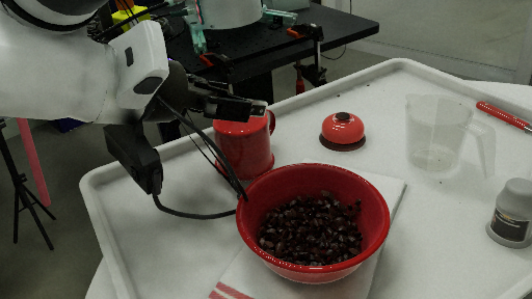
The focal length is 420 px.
### Jaw opening for the red desk bell? Reply in plain English.
Close to 6.4 centimeters.

### Quick one: depth of the dark beans at pixel column 301, row 242? Reply in plain English.
Its depth is about 48.5 centimeters.

### What is the depth value of the clear measuring cup? Reply in plain English.
The clear measuring cup sits about 60.1 centimeters away.

### In this picture, how far from the camera is the red bowl at pixel column 376, row 220? Reply in plain English.
It's roughly 45.5 centimeters from the lens.

